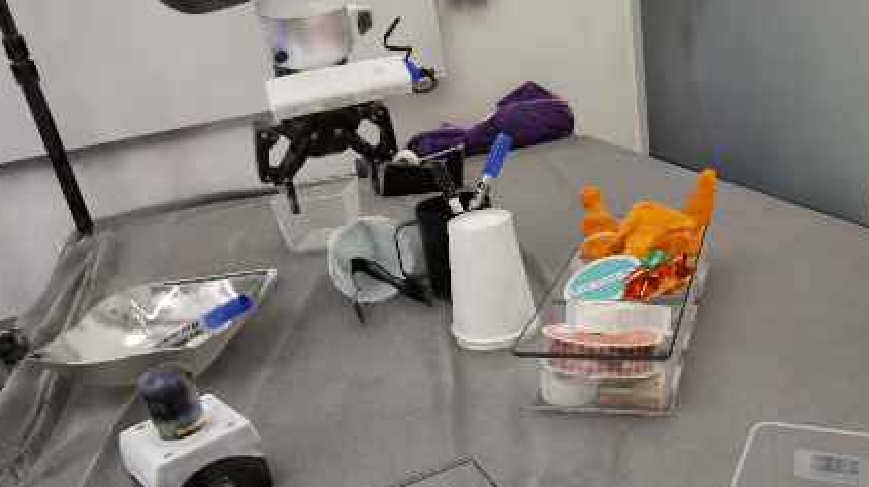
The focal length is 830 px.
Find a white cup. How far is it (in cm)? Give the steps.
Pixel: (490, 245)
Endpoints: (490, 210), (493, 349)
Size in pixels = sqrt((493 - 490)^2 + (349 - 210)^2) = 139 px
Actual size ≈ 13.4 cm
Depth = focal length * actual size / size in pixels = 830 * 13.4 / 139 = 80.0 cm
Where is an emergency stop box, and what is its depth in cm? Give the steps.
Pixel: (168, 461)
Endpoints: (125, 472), (240, 415)
Size in pixels = sqrt((240 - 125)^2 + (472 - 415)^2) = 128 px
Actual size ≈ 9.4 cm
Depth = focal length * actual size / size in pixels = 830 * 9.4 / 128 = 61.0 cm
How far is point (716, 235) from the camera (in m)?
0.983
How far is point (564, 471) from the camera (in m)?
0.593
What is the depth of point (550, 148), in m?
1.504
